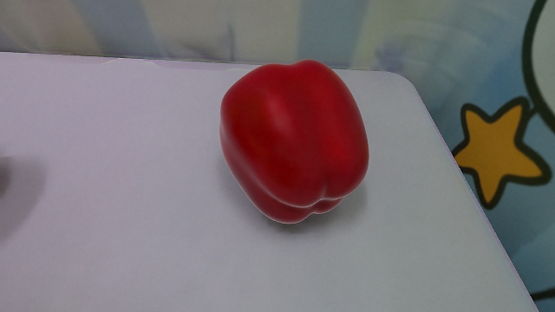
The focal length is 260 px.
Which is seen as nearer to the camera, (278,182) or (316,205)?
(278,182)

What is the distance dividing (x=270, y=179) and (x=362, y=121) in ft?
0.186

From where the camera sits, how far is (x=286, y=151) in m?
0.113

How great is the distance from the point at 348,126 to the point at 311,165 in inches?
1.07

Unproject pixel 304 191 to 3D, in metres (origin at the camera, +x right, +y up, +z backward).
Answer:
(0.012, -0.016, -0.116)

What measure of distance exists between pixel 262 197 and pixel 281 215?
1.4 cm

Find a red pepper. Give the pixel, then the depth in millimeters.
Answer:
(297,132), 114 millimeters

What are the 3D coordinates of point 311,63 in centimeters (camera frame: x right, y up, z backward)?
(1.8, 4.8, -13.3)

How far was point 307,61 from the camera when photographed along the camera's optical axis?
0.134 m

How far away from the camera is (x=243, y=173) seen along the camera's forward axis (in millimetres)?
133

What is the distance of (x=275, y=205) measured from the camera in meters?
0.130

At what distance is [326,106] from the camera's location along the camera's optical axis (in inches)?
4.83

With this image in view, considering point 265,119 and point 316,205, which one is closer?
point 265,119

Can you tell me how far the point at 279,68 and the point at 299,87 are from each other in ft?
0.046

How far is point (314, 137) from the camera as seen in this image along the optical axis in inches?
4.61

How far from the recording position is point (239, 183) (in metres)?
0.142

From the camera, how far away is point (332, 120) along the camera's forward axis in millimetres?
121
